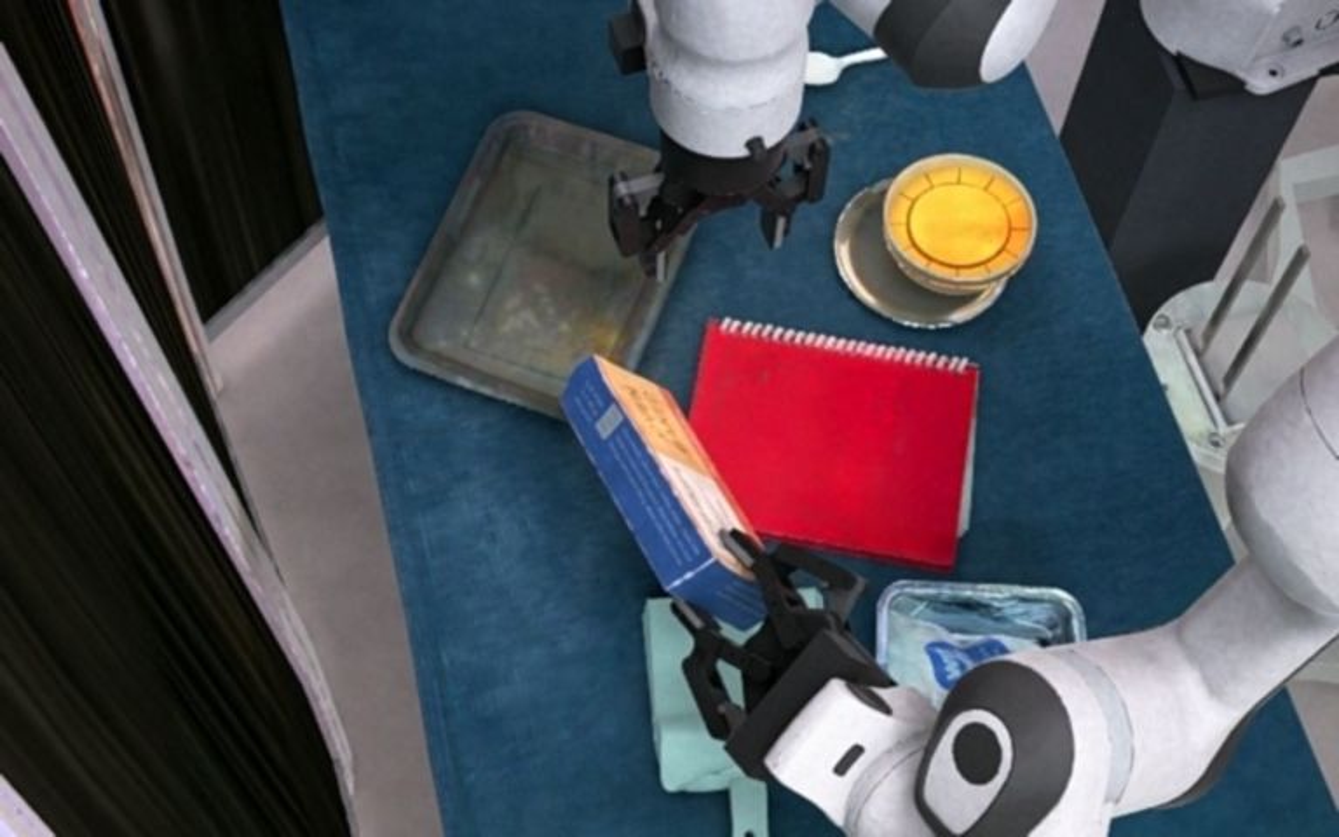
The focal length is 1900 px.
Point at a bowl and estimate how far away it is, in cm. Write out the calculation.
Location: (890, 238)
Edges: (884, 224), (1037, 224)
Size in the image = 1037 − 884 = 153 px
Real size ≈ 11.9 cm
Depth = focal length × real size / size in the image = 1900 × 11.9 / 153 = 147.8 cm
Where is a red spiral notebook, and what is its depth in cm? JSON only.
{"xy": [811, 414], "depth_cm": 143.1}
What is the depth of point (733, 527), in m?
1.247
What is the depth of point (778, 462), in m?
1.410
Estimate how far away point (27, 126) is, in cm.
101.9
